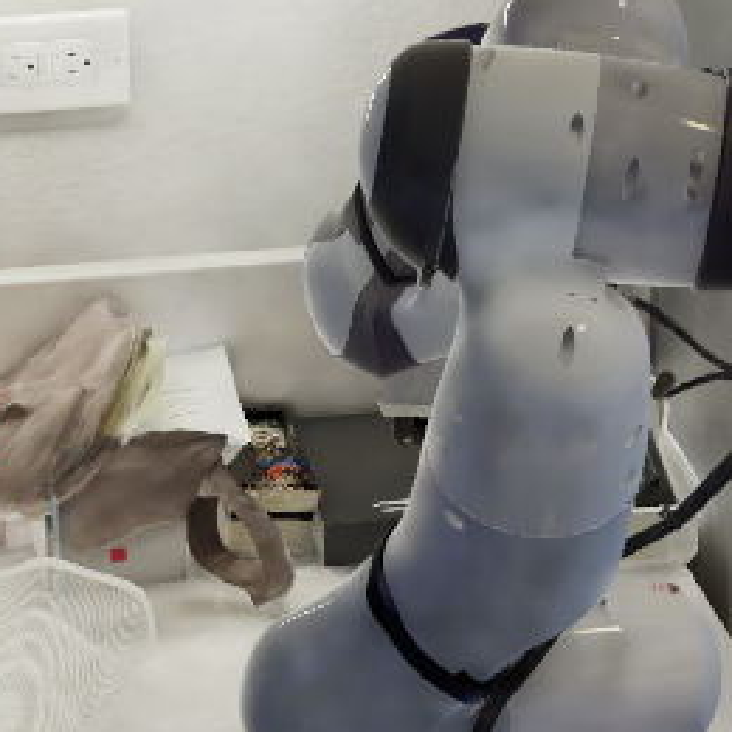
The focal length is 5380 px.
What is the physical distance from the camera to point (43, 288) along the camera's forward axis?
145.25 inches

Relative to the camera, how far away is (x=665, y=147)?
2595 mm

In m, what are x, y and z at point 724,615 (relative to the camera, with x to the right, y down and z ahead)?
(0.244, 0.169, 3.648)

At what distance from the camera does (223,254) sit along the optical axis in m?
3.729

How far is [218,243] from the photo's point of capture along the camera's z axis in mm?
3731

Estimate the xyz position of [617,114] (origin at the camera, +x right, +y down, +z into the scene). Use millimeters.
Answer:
(122, -122, 2597)

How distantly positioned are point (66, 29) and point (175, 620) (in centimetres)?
41.3

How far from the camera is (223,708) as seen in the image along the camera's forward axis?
3.431 m

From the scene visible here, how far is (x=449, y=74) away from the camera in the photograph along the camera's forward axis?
2604 millimetres

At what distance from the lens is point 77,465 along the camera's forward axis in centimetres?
352.6

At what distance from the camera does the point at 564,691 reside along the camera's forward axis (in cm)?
278.1
